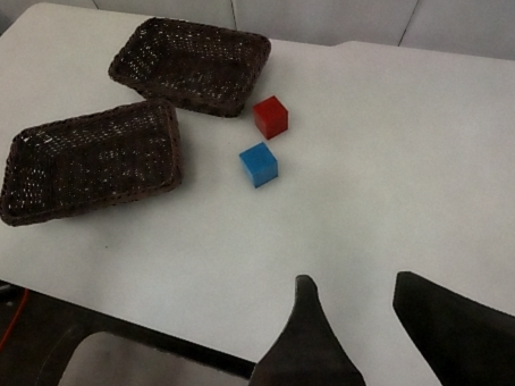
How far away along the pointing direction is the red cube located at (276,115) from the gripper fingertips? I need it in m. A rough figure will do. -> 0.37
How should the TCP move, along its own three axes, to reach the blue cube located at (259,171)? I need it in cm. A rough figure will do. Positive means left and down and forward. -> 6, -2, 29
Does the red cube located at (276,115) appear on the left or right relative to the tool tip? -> left
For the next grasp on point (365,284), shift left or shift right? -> right
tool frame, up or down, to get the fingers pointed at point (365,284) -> down
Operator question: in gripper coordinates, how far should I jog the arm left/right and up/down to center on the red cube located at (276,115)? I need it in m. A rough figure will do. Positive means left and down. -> 0.03, -0.12
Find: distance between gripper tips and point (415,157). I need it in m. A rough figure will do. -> 0.42
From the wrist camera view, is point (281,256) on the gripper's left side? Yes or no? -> yes
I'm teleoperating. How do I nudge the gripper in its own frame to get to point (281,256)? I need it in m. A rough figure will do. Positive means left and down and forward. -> 0.02, 0.11, 0.25
